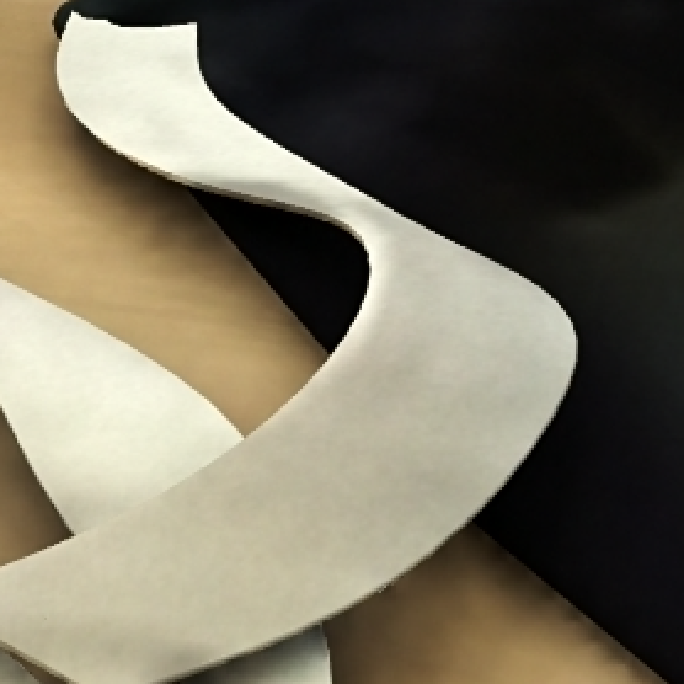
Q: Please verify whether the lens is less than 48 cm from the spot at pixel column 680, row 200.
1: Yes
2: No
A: 1
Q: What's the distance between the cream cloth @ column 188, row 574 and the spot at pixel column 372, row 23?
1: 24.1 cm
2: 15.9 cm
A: 2
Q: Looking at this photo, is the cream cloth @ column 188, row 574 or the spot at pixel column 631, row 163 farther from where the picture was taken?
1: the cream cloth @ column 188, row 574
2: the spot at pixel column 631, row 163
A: 2
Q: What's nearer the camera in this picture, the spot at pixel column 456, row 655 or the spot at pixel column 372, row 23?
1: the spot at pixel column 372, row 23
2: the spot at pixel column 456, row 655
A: 2
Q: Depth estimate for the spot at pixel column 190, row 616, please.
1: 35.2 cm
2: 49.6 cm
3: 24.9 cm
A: 3
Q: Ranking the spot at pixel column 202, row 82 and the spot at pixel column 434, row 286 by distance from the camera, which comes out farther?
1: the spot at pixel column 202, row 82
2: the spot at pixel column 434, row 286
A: 1
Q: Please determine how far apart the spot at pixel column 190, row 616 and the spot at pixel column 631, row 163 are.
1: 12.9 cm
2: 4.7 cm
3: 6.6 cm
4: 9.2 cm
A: 1
